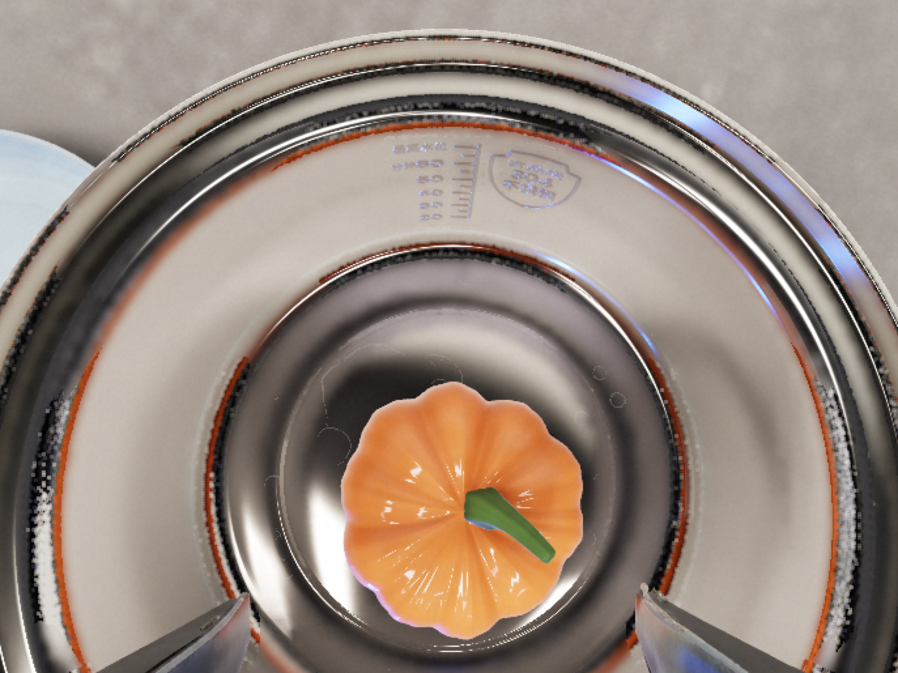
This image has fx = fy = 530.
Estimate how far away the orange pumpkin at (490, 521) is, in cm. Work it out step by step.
Real size ~ 7.2 cm
Edges: (343, 475), (575, 548)
Size in pixels = sqrt((575 - 343)**2 + (548 - 475)**2) = 243 px
Depth = focal length * real size / size in pixels = 530 * 7.2 / 243 = 15.7 cm
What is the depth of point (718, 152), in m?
0.144
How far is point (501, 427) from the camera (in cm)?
15.8
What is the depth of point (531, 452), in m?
0.158
